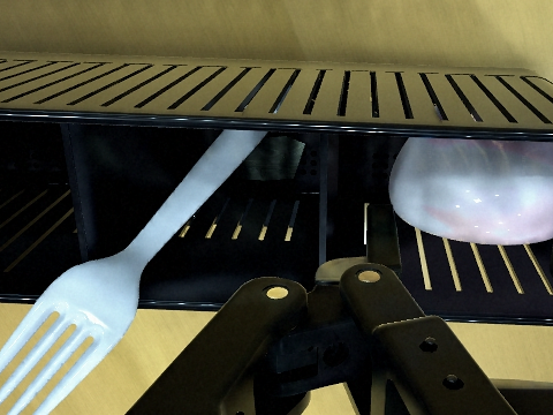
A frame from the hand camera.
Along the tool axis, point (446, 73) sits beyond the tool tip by 0.095 m.
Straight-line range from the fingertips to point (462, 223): 0.021 m.
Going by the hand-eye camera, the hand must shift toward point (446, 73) up.
